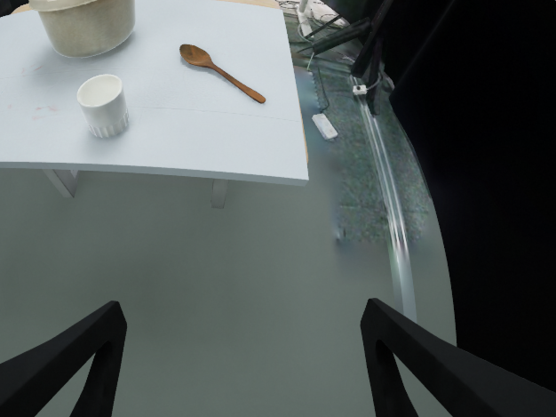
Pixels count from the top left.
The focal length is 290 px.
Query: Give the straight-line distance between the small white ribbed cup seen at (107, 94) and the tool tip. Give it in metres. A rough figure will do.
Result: Close to 0.39 metres.
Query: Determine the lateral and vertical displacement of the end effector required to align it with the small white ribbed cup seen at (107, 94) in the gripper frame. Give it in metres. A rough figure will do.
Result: Move the gripper 0.20 metres left and 0.06 metres up.
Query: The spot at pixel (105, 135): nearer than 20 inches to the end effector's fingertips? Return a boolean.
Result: true
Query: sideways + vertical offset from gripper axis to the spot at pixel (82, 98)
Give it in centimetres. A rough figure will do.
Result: The sideways and vertical offset from the gripper's axis to the spot at pixel (82, 98) is 22 centimetres left and 6 centimetres up.
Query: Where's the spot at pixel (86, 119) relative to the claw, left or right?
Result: Left, judging by the image.
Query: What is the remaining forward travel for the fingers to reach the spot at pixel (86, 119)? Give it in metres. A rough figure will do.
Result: It's 0.28 metres.
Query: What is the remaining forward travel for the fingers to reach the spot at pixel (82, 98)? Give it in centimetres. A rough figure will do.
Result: Still 29 centimetres.
